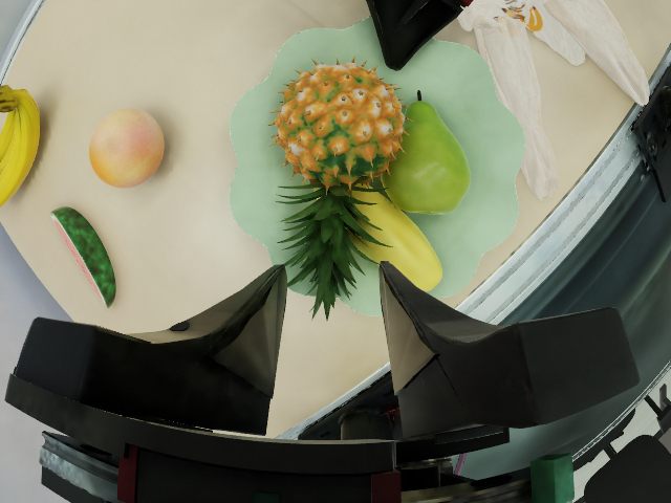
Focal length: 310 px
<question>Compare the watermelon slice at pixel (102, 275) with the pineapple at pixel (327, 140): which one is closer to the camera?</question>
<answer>pineapple</answer>
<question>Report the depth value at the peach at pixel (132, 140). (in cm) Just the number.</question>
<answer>20.7</answer>
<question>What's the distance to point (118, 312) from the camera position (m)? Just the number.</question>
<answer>0.329</answer>
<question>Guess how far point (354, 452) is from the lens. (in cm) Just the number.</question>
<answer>2.4</answer>
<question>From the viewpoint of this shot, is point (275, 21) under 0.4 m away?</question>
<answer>Yes</answer>
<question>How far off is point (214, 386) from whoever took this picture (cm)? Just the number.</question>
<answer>7.0</answer>
